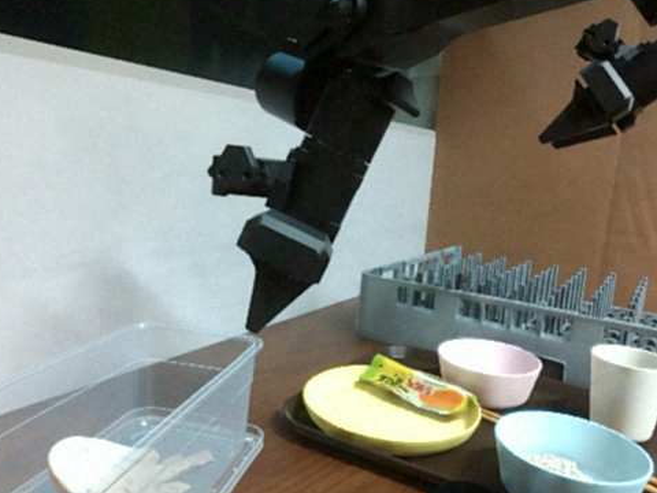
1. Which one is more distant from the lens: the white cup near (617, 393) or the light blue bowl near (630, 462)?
The white cup.
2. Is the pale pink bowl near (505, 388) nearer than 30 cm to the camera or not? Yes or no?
No.
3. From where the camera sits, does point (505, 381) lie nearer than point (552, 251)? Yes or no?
Yes.
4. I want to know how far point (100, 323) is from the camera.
~62.2 cm.
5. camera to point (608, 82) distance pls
~56.8 cm.
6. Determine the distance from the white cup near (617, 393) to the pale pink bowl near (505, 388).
~11.0 cm.
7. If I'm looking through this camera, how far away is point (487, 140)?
~128.9 cm.
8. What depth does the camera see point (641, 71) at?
~60.7 cm.
